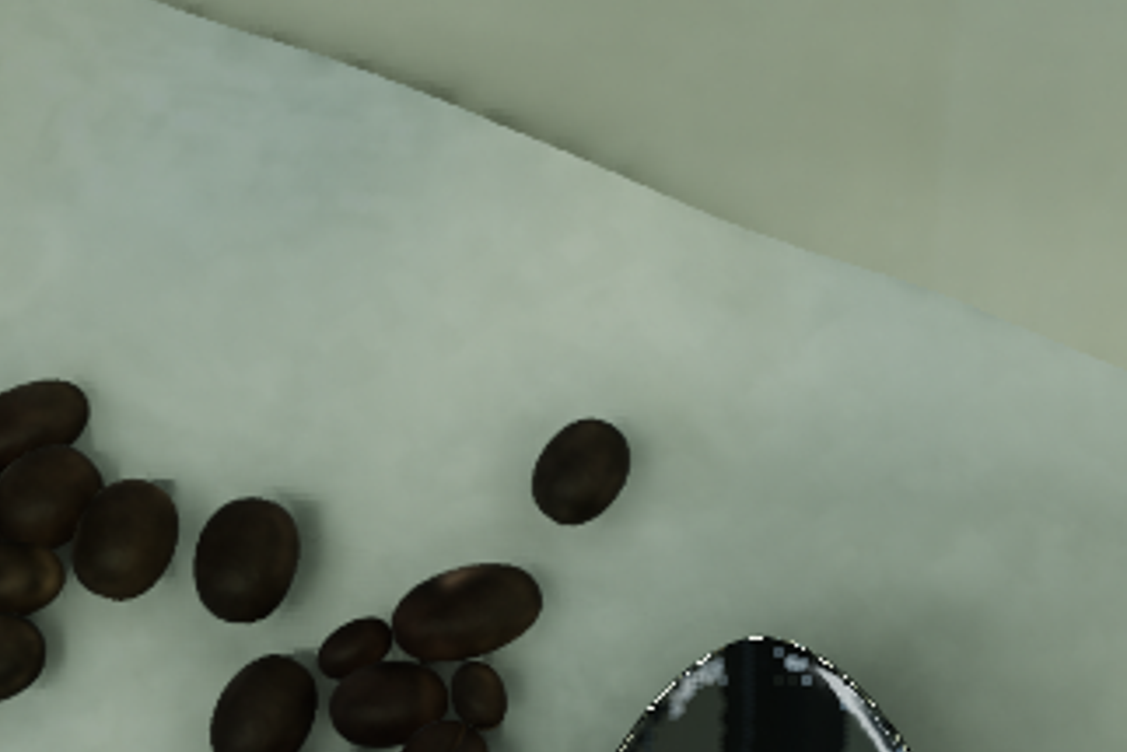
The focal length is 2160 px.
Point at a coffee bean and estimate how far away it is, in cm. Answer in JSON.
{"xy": [582, 449], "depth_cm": 18.9}
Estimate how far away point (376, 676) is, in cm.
18.3
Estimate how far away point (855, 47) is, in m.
0.213
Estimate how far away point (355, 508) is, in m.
0.191
